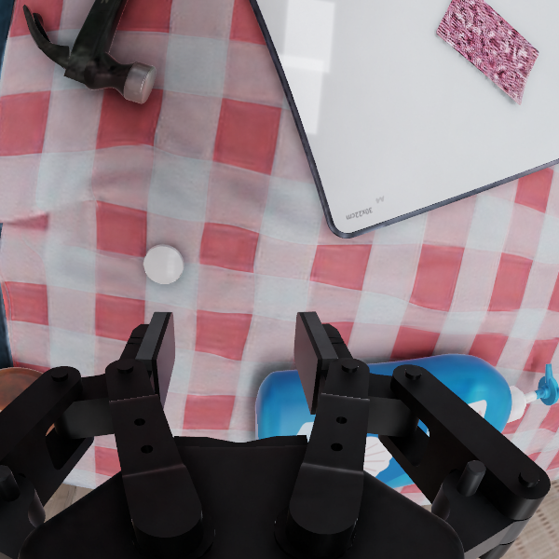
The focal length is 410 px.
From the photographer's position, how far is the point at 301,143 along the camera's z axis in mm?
272

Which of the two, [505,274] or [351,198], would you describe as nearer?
[351,198]

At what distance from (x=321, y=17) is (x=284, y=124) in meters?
0.081

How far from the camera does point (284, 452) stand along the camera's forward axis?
0.282ft

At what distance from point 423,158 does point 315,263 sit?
112mm

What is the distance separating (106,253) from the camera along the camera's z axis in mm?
282

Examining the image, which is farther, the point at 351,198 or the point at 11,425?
the point at 351,198

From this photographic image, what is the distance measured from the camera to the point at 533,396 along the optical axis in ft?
1.127

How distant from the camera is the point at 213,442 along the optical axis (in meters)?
0.089

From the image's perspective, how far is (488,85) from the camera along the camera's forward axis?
26.6 centimetres

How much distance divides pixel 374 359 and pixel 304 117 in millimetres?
204

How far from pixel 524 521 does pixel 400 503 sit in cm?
3.2

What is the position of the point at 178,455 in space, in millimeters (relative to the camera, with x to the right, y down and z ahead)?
(-19, 35, 75)

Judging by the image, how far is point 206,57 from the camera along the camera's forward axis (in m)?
0.243

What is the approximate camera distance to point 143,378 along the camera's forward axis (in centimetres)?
10.6

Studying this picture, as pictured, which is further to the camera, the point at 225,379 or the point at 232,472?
the point at 225,379

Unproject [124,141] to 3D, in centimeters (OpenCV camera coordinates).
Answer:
(-10.6, -9.5, 25.6)

